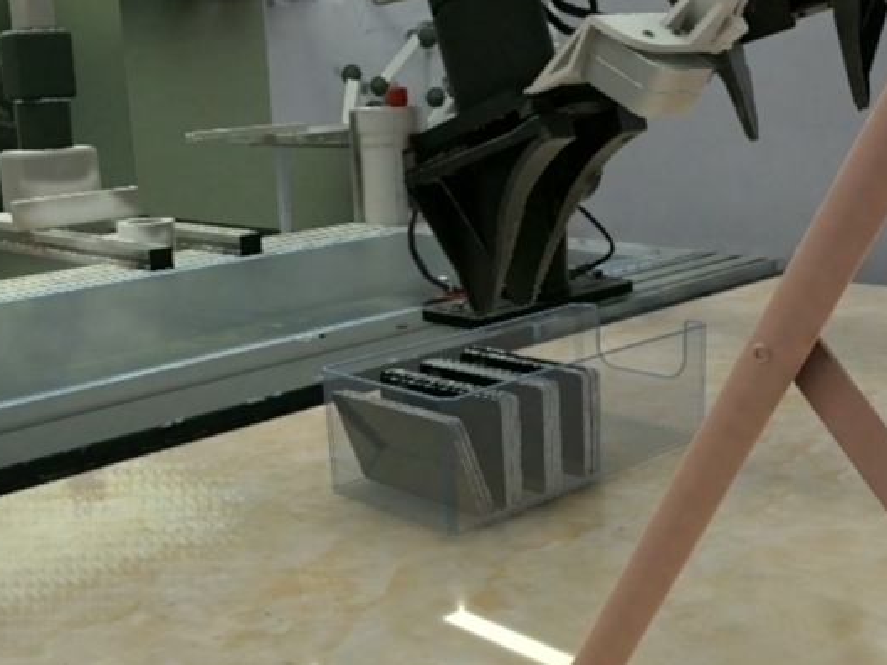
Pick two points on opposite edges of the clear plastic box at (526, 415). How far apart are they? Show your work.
Physical size ≈ 20.9 cm
Edges: (330, 465), (705, 371)
Apparent size = √((705 − 330)² + (465 − 371)²) = 387 px
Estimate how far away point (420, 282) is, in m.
1.154
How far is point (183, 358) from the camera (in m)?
0.899
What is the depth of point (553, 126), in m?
0.550
